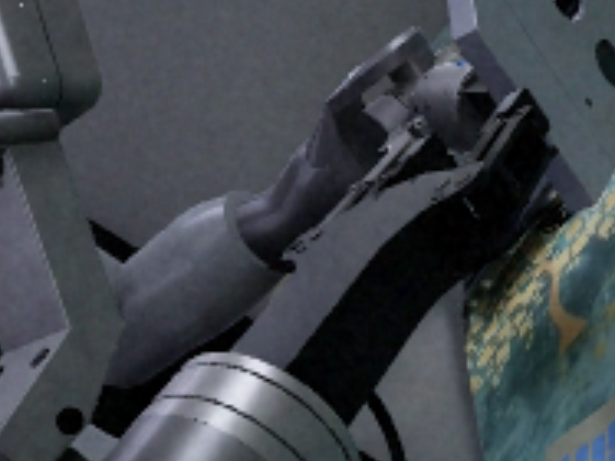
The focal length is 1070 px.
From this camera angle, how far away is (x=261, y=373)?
274 mm

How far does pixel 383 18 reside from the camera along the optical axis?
2.12 meters

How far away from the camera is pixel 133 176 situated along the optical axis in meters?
2.27

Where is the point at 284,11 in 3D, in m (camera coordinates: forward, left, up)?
(2.136, 0.041, 0.429)

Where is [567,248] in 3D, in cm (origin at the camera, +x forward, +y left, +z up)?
(78.6, -19.5, -1.4)

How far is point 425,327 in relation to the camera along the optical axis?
162.0 centimetres

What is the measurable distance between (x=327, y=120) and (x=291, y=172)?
5.3 cm

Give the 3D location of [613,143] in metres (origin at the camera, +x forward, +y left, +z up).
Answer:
(0.438, -0.129, 0.037)

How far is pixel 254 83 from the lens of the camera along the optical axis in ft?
7.18

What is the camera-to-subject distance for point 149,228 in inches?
90.83

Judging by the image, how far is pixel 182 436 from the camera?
10.30 inches

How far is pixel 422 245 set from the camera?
316mm

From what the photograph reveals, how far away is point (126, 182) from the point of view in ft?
7.47

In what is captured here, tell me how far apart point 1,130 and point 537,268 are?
0.62 meters
